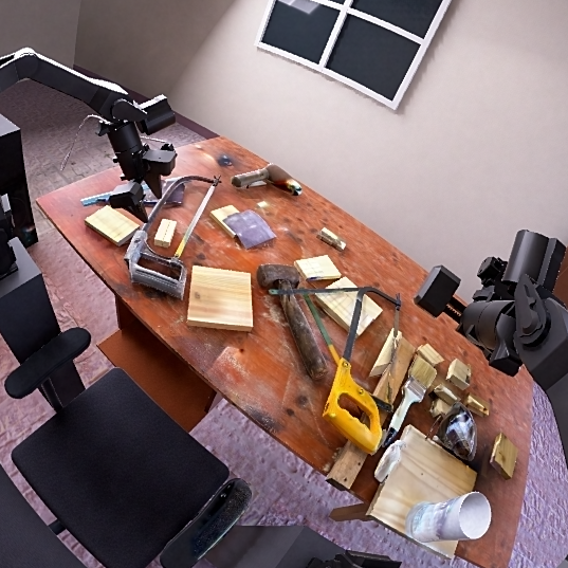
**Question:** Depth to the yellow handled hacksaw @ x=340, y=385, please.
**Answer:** 54.5 cm

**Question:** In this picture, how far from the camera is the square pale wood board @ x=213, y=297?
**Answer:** 61.5 cm

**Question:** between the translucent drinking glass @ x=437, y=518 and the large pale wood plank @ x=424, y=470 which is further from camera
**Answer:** the large pale wood plank

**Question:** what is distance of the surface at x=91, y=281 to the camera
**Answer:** 148.9 cm

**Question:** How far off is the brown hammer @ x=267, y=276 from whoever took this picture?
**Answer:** 67.2 cm

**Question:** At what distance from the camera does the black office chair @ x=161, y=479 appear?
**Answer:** 68.1 cm

